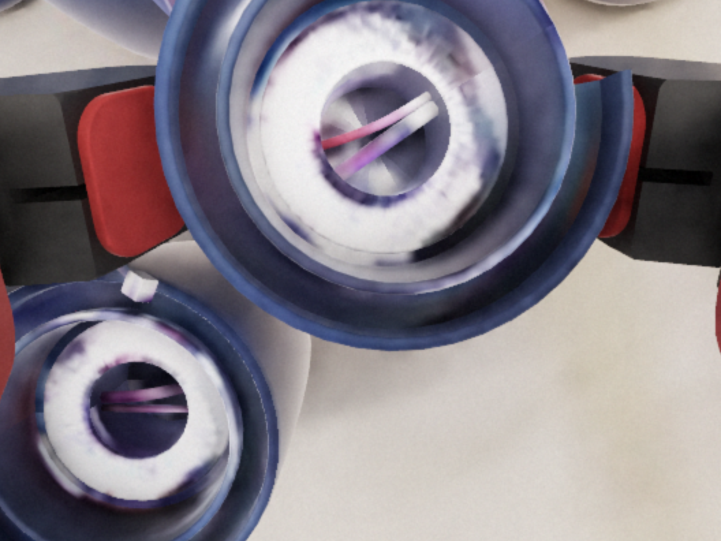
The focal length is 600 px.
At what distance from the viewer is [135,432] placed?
0.194m

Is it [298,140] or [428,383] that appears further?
[428,383]

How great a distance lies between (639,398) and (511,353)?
6.2 cm

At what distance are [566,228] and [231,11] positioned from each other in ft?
0.252

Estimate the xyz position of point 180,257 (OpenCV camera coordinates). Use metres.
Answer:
(-0.054, -0.004, 0.181)

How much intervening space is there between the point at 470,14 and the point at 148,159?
0.076 metres

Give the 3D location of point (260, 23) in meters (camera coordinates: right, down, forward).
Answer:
(-0.019, -0.046, 0.112)

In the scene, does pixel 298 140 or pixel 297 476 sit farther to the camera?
pixel 297 476

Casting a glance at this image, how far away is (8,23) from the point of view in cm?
24.9

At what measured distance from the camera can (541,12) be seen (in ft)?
0.362

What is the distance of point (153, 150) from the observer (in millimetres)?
132

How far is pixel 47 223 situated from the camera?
11.9 centimetres

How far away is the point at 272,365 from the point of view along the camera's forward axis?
0.162 metres

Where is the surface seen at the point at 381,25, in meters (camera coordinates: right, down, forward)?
(0.005, -0.053, 0.129)

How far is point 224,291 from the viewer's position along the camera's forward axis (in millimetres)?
167

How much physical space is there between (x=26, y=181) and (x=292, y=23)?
6.2 cm

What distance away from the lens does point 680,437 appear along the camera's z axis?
0.272 metres

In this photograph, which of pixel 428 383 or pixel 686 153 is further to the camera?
pixel 428 383

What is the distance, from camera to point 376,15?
12.9cm

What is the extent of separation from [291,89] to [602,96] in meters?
0.064
